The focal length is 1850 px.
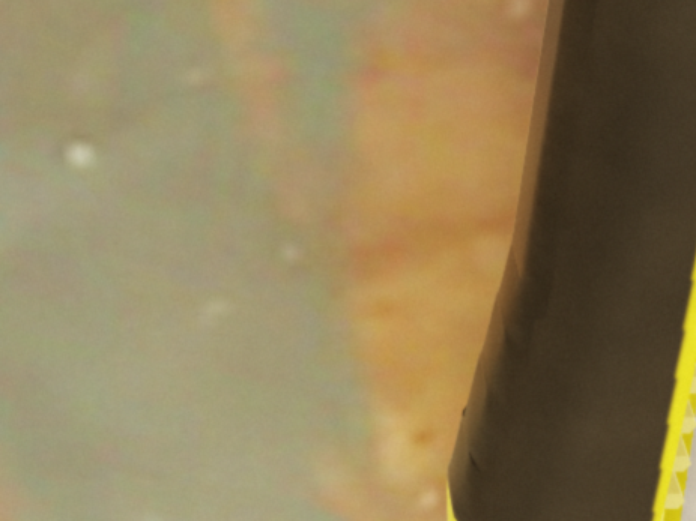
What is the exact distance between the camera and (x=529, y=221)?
0.16 meters

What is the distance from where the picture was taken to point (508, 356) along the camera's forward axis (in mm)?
164

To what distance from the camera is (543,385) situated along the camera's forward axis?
162 mm

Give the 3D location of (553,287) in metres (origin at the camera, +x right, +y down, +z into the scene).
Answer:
(0.017, 0.002, 0.157)

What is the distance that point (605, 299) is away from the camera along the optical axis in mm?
156

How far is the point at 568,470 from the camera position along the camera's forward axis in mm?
166

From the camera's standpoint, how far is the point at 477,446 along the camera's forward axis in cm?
17.1

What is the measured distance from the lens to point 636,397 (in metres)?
0.16

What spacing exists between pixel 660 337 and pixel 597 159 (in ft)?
0.06

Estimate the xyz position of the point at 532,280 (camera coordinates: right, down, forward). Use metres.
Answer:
(0.016, 0.002, 0.159)

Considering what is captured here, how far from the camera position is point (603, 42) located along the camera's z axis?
0.470 ft

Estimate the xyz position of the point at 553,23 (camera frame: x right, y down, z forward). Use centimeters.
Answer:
(1.7, -1.9, 14.9)

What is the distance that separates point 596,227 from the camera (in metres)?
0.15

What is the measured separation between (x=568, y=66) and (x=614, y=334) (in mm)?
25
